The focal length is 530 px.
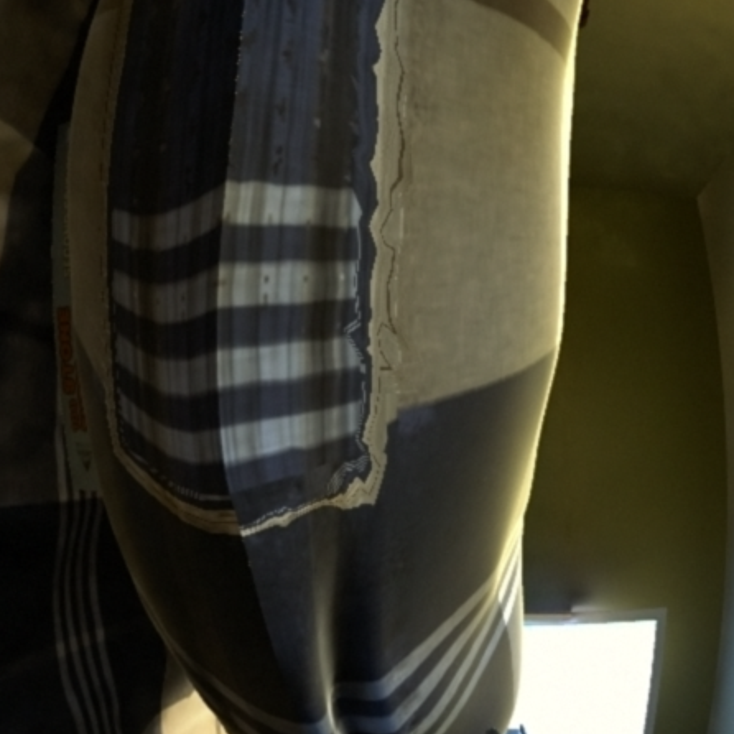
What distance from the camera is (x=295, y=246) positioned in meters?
0.066

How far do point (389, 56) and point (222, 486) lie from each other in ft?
0.210

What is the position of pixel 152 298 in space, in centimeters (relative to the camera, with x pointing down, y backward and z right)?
(-1.0, -7.2, -3.1)

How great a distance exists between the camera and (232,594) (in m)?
0.077

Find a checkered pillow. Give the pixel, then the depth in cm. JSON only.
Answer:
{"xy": [275, 422], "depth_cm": 7.1}

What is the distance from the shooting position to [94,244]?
3.26 inches

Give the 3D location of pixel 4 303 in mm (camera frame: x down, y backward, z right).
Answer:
(-27, -195, -158)

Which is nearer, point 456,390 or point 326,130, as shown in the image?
point 326,130

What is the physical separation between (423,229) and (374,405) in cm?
2.8

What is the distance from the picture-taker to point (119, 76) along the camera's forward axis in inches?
2.82

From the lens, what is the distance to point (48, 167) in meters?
0.205

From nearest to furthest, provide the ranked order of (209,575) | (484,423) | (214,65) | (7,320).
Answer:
1. (214,65)
2. (209,575)
3. (484,423)
4. (7,320)

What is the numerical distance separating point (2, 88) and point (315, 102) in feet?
0.651

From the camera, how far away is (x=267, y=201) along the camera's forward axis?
0.202 feet

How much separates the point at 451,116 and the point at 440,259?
0.024m

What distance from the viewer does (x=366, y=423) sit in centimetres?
8.1

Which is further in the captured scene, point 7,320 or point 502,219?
point 7,320

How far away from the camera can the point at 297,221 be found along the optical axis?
0.065 meters
